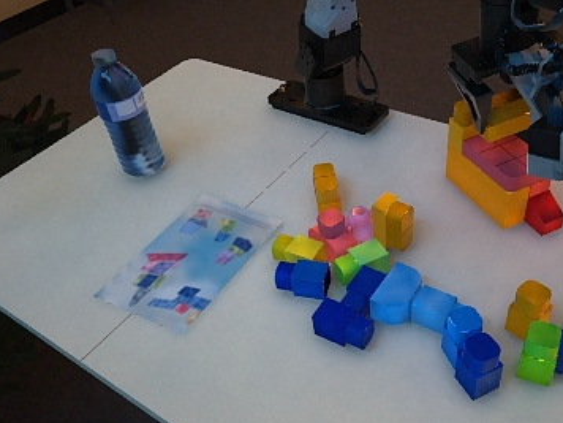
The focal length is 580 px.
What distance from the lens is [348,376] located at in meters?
0.582

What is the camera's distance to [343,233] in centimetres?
68.3

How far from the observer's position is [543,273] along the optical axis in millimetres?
645

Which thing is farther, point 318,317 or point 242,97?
point 242,97

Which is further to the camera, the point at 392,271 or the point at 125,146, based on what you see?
the point at 125,146

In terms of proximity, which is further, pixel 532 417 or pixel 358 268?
pixel 358 268

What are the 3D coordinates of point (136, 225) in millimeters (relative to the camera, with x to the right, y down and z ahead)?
(-196, 20, 806)

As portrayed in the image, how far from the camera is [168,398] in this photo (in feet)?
1.946

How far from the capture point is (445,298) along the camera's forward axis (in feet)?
1.963

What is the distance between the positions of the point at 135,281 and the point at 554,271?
494 millimetres

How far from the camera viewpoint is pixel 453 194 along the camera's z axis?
0.766 m

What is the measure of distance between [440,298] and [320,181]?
23.7 centimetres

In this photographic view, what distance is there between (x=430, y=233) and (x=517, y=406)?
0.802 ft

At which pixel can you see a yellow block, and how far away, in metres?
(302,251), 0.680 metres

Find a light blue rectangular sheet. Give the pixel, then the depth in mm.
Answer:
[170, 292], 701 mm

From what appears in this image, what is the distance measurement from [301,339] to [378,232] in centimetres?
16.4

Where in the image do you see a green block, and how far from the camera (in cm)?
(535,347), 51.5 cm

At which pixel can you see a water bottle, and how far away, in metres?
(117, 108), 0.806 metres

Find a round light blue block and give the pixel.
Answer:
(397, 292)

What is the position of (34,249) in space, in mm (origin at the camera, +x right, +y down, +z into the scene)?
(-329, 51, 797)

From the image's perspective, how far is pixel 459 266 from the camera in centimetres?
66.9

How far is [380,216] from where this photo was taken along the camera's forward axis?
676mm
